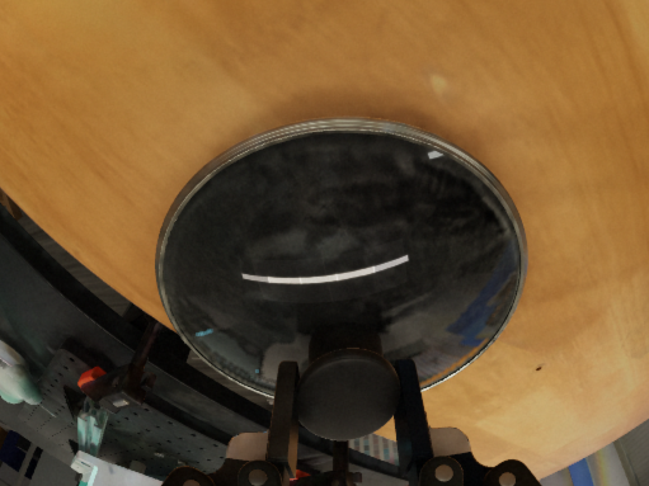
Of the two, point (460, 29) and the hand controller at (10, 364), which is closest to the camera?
point (460, 29)

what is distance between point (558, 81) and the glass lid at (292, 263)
12.8 cm

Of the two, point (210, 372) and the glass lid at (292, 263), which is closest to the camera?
the glass lid at (292, 263)

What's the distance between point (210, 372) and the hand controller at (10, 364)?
138.5 cm

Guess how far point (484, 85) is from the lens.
11.0 cm

